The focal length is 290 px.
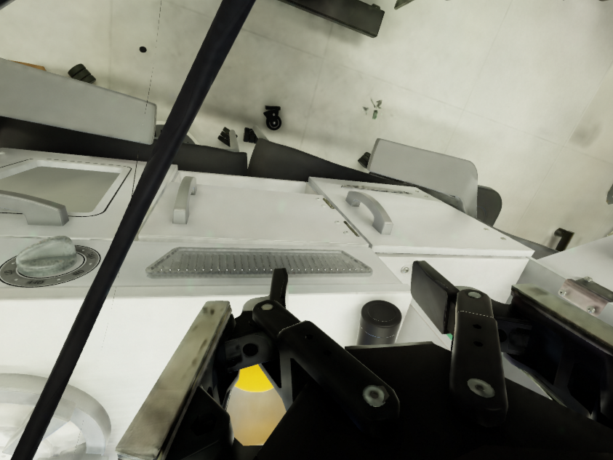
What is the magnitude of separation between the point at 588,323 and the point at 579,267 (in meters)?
0.402

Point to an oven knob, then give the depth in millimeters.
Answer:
(59,258), 212 millimeters

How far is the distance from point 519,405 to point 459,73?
4.273 feet

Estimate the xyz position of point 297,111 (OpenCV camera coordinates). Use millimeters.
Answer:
(-35, -406, 1007)

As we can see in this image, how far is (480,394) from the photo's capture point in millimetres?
69

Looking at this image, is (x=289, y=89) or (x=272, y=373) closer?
(x=272, y=373)

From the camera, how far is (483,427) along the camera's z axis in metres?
0.068

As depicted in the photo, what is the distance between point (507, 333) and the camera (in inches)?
4.54

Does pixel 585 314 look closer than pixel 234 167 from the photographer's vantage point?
Yes

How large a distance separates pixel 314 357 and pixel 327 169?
58.6cm

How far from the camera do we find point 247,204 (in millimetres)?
391

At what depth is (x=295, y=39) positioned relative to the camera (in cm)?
91.5

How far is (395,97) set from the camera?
1073mm

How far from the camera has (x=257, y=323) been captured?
4.40 inches

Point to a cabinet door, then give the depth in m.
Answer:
(422,216), 0.472 m

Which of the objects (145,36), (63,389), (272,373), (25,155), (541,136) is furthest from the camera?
(541,136)

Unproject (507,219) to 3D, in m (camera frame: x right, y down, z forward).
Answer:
(0.993, -0.053, 1.475)

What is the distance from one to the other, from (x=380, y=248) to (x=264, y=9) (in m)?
0.875

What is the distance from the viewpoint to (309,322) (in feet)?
0.321
